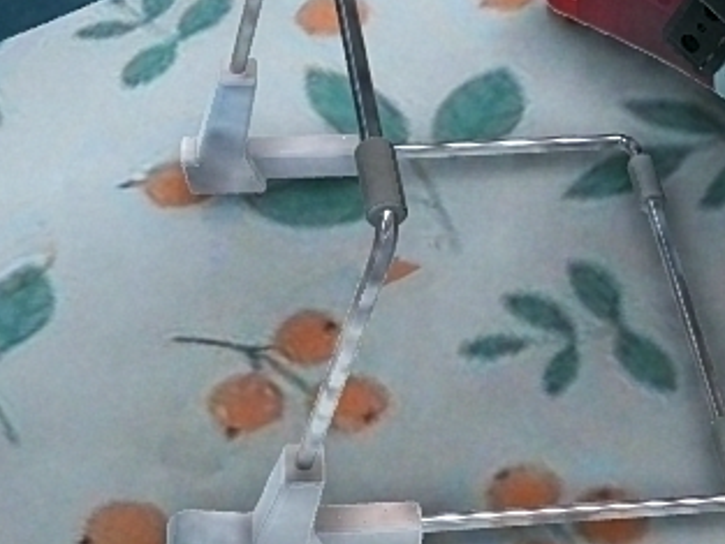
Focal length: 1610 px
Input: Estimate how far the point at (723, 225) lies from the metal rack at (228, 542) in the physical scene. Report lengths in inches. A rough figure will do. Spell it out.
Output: eight inches
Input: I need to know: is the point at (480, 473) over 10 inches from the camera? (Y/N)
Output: Y
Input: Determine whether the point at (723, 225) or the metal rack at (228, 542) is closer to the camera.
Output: the metal rack at (228, 542)
